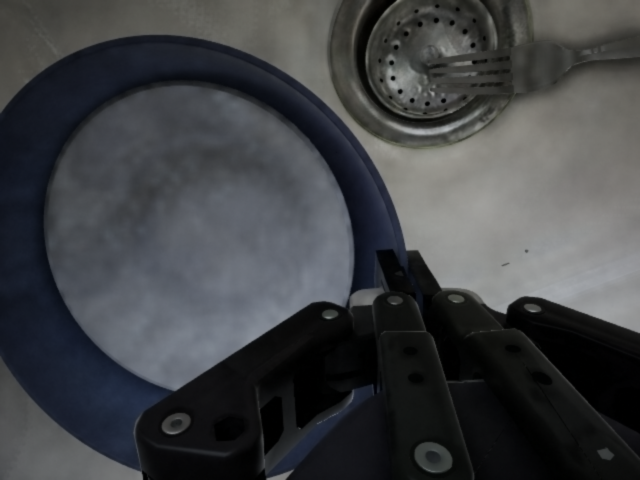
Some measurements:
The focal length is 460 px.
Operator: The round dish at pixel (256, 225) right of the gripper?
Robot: no
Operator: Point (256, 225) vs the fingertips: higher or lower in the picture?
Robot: Point (256, 225) is higher in the picture.
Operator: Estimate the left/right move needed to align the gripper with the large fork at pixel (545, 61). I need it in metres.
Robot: 0.100 m right, approximately.
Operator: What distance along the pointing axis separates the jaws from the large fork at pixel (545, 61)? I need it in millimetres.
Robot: Close to 116 mm.
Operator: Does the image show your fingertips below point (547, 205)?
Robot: Yes.
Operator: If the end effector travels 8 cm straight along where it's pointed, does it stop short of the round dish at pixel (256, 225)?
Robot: no
